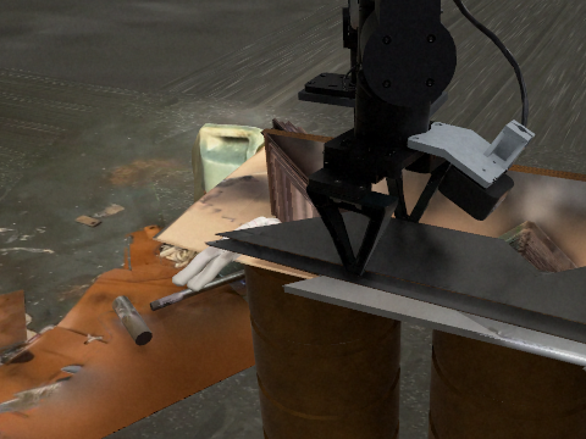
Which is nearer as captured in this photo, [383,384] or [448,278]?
[448,278]

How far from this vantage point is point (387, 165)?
1.609 feet

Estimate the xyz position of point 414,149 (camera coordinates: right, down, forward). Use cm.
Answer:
(9.0, -5.2, 51.0)

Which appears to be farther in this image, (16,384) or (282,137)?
(16,384)

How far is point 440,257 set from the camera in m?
0.55

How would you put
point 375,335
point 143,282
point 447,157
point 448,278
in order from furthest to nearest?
point 143,282, point 375,335, point 448,278, point 447,157

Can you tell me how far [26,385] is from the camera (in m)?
1.27

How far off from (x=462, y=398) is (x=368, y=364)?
0.12m

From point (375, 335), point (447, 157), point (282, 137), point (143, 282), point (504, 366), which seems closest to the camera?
point (447, 157)

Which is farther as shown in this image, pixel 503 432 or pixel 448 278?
pixel 503 432

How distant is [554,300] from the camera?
49.2cm

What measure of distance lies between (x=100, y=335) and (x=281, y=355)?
0.73 m

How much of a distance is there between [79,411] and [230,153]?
0.57m

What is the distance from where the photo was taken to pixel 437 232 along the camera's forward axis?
591 mm

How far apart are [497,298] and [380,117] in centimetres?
15.7

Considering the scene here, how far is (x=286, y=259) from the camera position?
1.917 feet

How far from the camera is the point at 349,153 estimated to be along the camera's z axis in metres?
0.51

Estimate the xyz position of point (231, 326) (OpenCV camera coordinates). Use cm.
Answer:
(-12.1, 21.0, 137.5)

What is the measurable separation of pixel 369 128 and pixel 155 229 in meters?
1.28

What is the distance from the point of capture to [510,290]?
1.661ft

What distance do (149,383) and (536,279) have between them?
891 millimetres

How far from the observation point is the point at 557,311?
48.0cm

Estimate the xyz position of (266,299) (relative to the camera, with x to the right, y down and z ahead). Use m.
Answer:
(-0.027, 0.083, 0.725)
